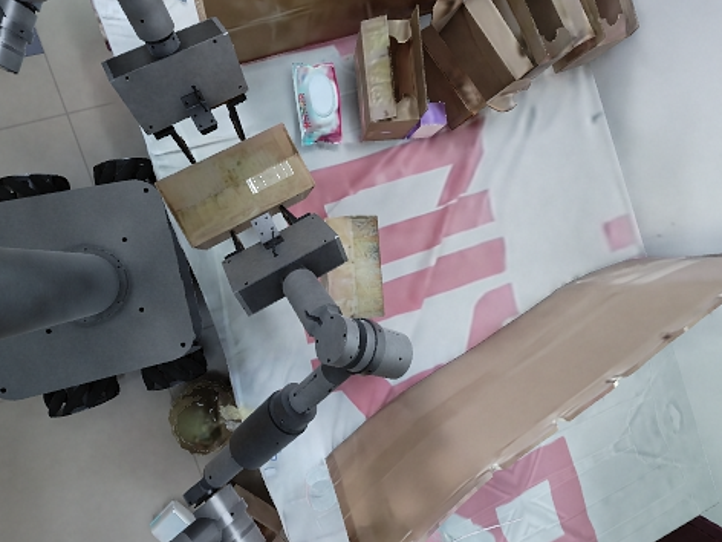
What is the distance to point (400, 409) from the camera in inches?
36.01

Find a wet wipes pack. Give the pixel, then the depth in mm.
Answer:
[314,106], 858 mm

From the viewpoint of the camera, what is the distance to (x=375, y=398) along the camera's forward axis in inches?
38.62

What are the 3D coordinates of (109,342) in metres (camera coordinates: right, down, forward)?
(-0.649, 0.183, 1.020)

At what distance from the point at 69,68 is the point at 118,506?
1423 millimetres

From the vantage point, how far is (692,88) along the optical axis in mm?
910

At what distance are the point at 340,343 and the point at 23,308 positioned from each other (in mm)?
559

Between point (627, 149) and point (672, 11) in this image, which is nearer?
point (672, 11)

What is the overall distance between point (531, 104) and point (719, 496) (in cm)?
127.2

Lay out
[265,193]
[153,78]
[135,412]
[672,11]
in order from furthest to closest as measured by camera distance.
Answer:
[135,412]
[672,11]
[265,193]
[153,78]

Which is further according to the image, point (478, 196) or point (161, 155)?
point (478, 196)

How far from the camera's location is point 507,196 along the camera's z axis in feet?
3.454

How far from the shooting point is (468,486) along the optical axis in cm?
58.4

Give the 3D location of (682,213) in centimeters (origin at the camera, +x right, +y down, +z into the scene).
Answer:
(81.3, -14.6, 102.9)

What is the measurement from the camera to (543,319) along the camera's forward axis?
96.6cm

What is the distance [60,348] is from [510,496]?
1213mm

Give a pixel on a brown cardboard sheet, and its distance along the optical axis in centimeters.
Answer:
[438,470], 65.4 centimeters

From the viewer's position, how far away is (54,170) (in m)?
1.245

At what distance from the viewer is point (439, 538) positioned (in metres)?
1.023

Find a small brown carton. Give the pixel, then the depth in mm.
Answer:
[390,103], 813 mm
